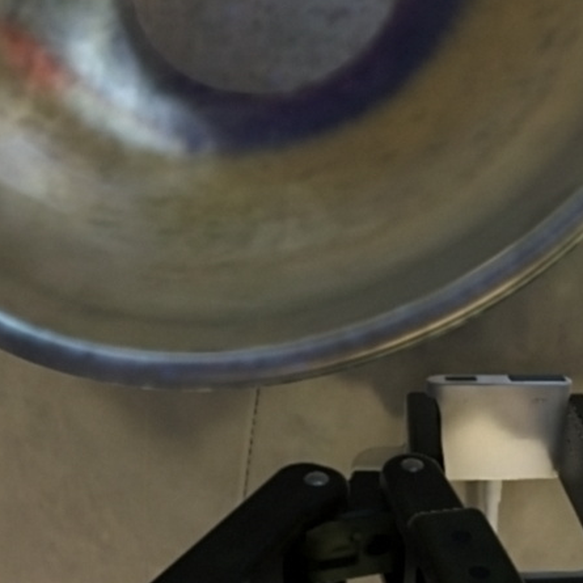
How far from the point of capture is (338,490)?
0.364ft

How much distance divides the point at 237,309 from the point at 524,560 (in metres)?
0.132

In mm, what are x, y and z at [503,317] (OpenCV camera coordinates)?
(59, 7, 173)

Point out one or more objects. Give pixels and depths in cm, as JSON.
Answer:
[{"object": "silver metal bowl", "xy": [152, 32], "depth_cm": 17.1}, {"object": "white dongle", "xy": [533, 414], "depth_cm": 15.1}]

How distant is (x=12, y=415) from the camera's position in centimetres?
19.9

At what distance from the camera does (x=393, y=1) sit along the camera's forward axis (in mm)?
161

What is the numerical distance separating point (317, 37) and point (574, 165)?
89 mm

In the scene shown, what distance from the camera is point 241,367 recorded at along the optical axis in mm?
105

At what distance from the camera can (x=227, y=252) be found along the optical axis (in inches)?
5.80

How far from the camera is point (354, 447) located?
0.606 ft

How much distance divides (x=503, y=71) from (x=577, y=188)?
2.25 inches

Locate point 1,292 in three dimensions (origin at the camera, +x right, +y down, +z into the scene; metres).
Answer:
(-0.057, 0.000, 0.118)

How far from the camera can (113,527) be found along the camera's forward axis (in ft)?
0.658

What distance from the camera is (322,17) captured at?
16.5 cm
